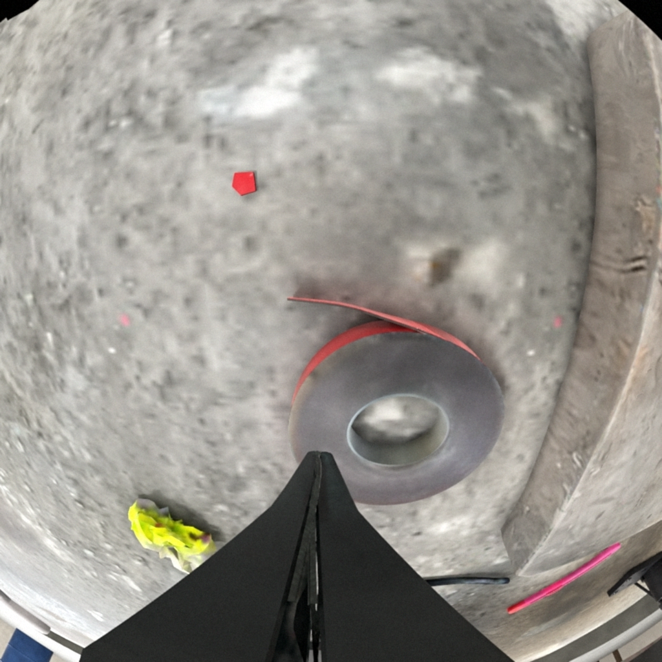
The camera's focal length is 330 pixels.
How far to the left or right of where the gripper is pointing is the yellow wrapper scrap @ x=158, y=524? Round it.

That's 0.10 m left.

The pink utility knife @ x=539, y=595 — left of the gripper or not? Write 1 for yes and 0 for no.

0

Estimate how much forward motion is left before the fingertips come level with the yellow wrapper scrap @ x=158, y=524. Round it.

About 0.03 m, forward only.

What's the remaining forward stroke to the tape roll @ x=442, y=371? Round it.

Around 0.03 m forward.

From the fingertips, how would one move along the gripper's axes to arrive at the red scrap @ x=243, y=186? Round it.

0.03 m left, 0.08 m up and 0.05 m forward to reach the red scrap @ x=243, y=186.

For the TCP to reach the thin black stick, what translation is needed in the TCP frame? Round it.

About 0.09 m right, 0.17 m down and 0.04 m forward.

For alignment with the tape roll, how should the TCP move sideways and vertically in the tool frame? Round it.

That's 0.05 m right and 0.02 m up.

